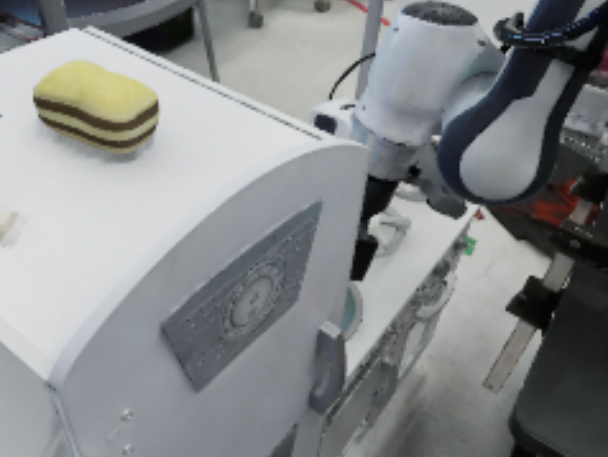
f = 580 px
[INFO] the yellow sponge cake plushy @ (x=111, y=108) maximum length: 3.3 inches
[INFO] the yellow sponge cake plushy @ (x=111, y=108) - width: 2.1 inches
